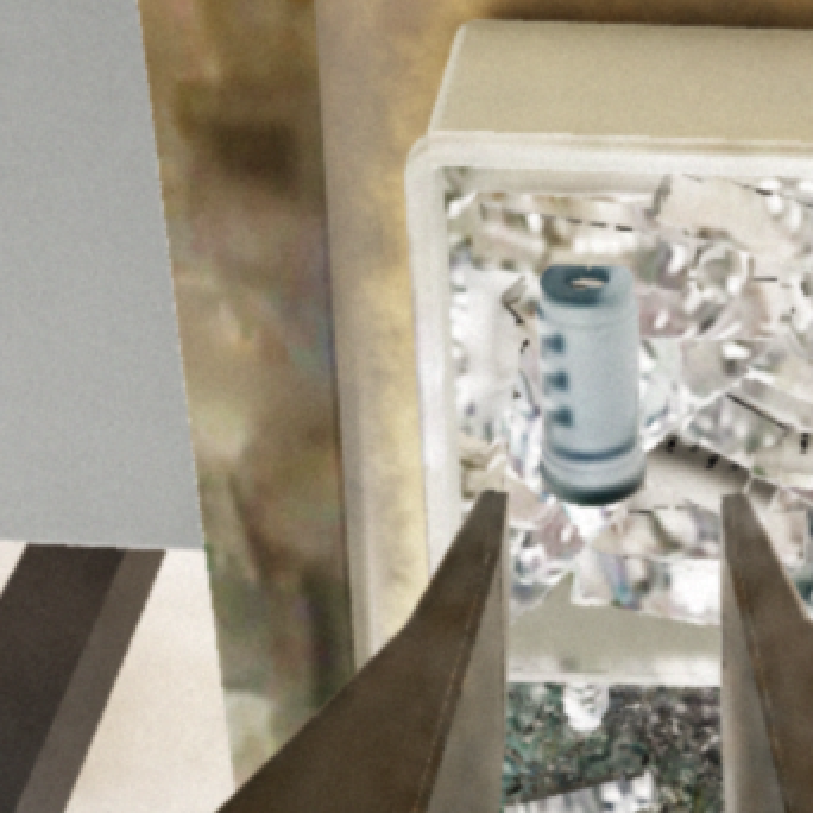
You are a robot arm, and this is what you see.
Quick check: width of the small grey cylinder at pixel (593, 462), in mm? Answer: 12mm
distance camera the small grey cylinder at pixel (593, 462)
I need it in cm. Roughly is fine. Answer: 19cm
